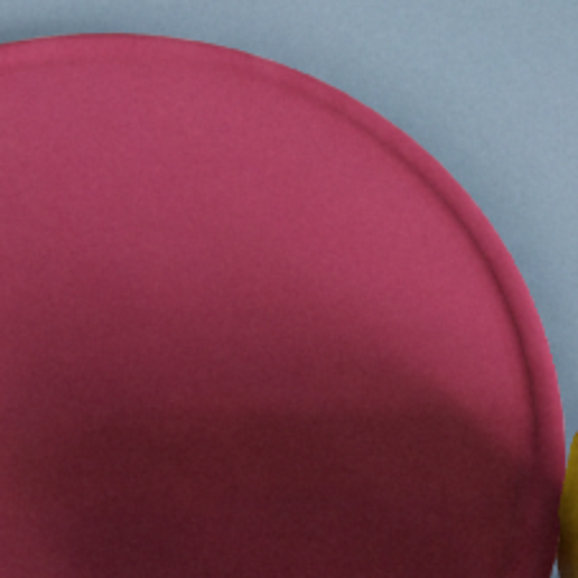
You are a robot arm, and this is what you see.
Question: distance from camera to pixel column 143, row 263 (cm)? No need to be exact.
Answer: Somewhere near 10 cm.

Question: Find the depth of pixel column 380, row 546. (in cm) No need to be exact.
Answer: Somewhere near 9 cm.

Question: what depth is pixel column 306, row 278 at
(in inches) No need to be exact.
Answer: It's about 4 in away.

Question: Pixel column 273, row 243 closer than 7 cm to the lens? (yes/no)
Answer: No

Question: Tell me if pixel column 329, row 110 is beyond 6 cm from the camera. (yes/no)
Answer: Yes

